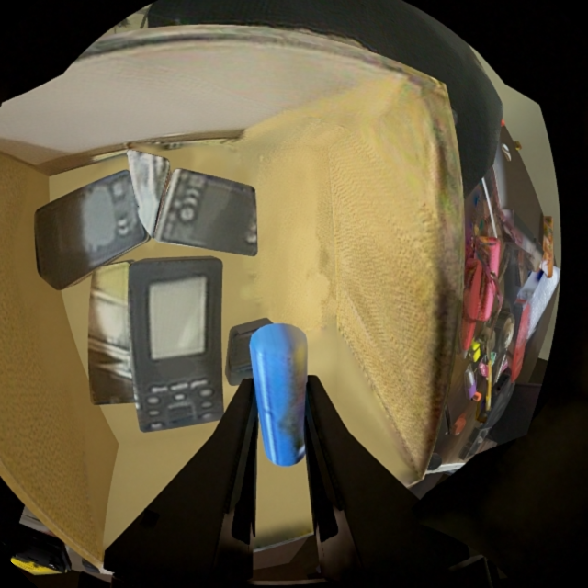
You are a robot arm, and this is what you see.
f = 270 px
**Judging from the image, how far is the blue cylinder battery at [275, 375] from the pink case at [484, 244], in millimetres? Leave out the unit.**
307

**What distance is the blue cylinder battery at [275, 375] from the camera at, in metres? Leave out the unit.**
0.08

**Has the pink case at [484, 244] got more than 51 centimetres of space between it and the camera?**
no

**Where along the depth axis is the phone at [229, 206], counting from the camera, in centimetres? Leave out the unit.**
12

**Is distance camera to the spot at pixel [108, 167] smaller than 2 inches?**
no

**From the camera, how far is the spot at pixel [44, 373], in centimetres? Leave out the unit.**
9

